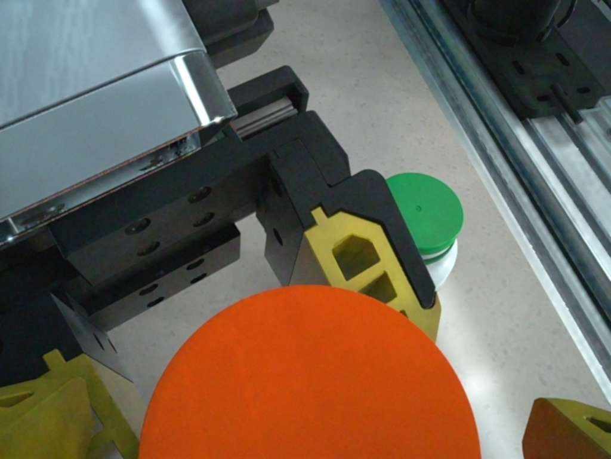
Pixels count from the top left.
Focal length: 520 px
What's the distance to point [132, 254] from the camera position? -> It's 5.2in away.
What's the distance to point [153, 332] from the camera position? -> It's 11.7in away.
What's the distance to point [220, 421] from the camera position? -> It's 3.1in away.
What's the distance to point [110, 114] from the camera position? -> It's 2.4in away.
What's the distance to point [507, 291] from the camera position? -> It's 12.7in away.
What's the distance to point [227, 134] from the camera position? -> It's 5.0in away.
